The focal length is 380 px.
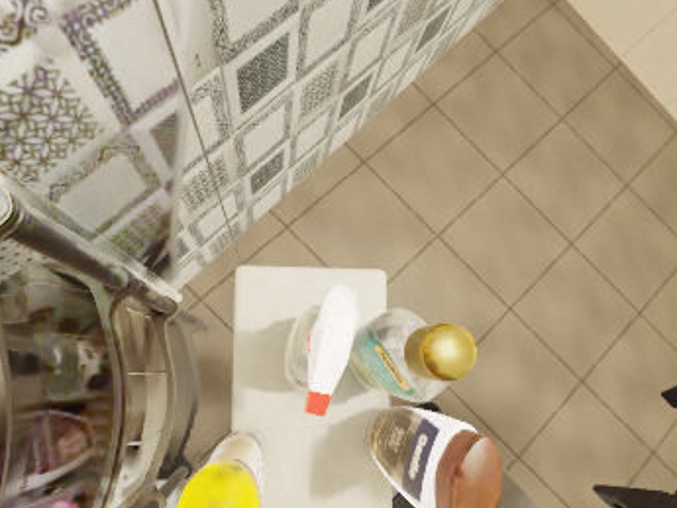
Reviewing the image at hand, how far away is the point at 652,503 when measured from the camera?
7.15 inches

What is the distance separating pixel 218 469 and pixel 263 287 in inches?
9.90

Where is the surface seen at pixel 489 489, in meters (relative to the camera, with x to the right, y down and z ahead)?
(0.102, 0.163, 0.233)

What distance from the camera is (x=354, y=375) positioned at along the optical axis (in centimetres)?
45.1

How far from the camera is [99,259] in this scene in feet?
1.19

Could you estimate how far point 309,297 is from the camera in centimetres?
47.2

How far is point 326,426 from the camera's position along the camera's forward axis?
0.43m

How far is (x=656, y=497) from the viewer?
18.3cm

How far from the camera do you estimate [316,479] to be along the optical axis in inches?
15.97

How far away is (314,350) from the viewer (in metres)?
0.25

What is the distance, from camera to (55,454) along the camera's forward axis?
1.094 feet

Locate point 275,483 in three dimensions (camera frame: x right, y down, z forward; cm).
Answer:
(-7.5, 27.4, 39.7)

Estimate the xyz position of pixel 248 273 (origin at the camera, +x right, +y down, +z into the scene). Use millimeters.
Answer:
(-114, 34, 468)

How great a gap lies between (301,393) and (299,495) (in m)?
0.12

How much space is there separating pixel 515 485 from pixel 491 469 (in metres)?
0.70
